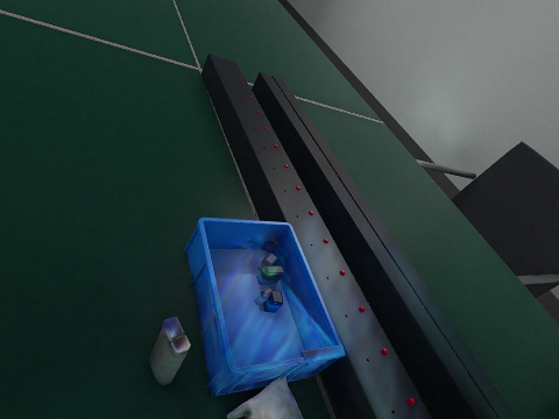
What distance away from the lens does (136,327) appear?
0.370 meters

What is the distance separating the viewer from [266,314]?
0.445m

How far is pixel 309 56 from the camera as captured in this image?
1.368 meters

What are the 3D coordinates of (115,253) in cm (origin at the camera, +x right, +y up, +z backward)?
(-18.4, -4.9, -42.1)

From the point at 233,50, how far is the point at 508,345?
95.3 cm

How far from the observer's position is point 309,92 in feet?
3.567

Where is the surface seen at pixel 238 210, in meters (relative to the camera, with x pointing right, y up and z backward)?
(-0.063, -0.001, -0.568)

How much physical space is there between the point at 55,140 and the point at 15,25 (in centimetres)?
33.0

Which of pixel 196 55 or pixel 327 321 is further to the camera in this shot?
pixel 196 55

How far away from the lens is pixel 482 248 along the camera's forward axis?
846mm

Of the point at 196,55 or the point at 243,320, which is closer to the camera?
the point at 243,320

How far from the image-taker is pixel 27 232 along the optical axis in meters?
0.392

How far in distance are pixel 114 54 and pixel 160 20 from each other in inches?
11.87

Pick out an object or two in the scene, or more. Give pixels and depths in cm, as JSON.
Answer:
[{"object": "black rail", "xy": [269, 179], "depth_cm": 56.6}, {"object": "lighter", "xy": [171, 346], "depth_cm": 31.1}, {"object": "blue parts bin", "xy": [292, 331], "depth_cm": 44.4}]

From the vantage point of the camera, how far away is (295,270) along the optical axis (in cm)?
47.0

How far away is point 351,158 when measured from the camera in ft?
2.895

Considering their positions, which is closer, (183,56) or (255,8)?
(183,56)

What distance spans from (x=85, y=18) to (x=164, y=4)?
1.152ft
